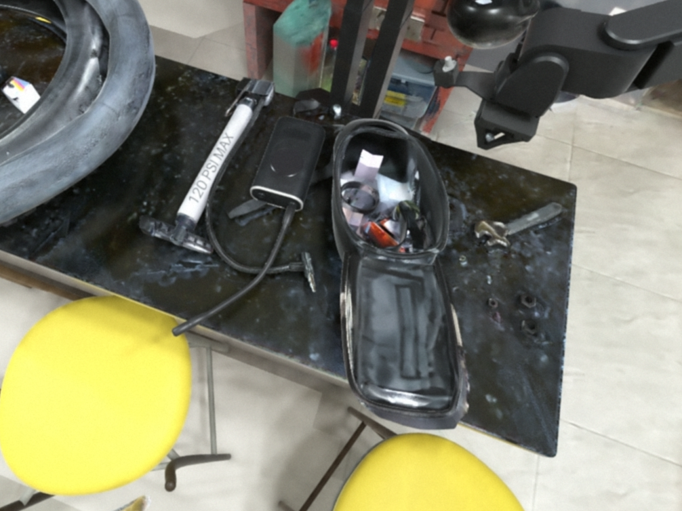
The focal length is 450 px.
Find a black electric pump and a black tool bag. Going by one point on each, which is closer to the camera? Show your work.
Black electric pump: at (302, 150), depth: about 66.0 cm
Black tool bag: at (386, 319), depth: about 50.4 cm
Compare the depths: 50.4 < 66.0
Answer: black tool bag
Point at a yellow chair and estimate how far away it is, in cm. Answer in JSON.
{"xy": [434, 501], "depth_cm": 75.9}
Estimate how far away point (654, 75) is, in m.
0.45
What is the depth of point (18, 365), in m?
0.83
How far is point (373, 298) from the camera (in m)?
0.52
